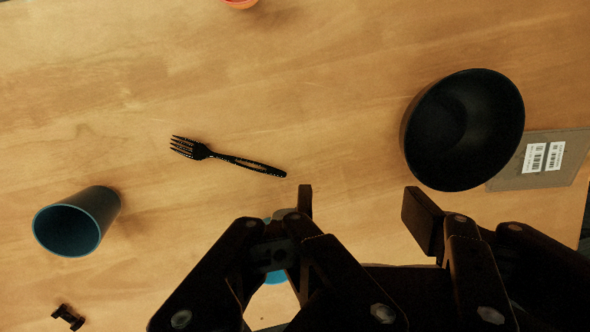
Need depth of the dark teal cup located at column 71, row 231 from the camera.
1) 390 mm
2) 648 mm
1
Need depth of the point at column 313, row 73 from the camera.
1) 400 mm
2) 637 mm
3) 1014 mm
1
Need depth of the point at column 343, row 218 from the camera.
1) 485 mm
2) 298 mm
1
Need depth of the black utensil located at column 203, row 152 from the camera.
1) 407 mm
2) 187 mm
1
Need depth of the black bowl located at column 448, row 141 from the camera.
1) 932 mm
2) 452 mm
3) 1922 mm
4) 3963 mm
2
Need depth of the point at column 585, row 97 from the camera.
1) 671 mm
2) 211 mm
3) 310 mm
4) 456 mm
4
